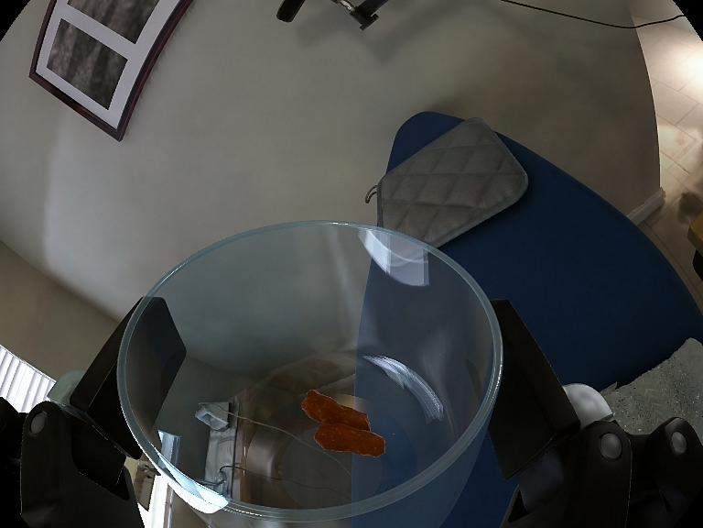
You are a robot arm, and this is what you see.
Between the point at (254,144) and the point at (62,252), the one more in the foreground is the point at (254,144).
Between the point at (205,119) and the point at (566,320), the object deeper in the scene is the point at (205,119).
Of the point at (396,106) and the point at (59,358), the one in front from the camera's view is the point at (396,106).
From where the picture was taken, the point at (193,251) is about 0.80 m away.
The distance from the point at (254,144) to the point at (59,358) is 1.32 m.
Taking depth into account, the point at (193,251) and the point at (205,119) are 0.43 m apart.
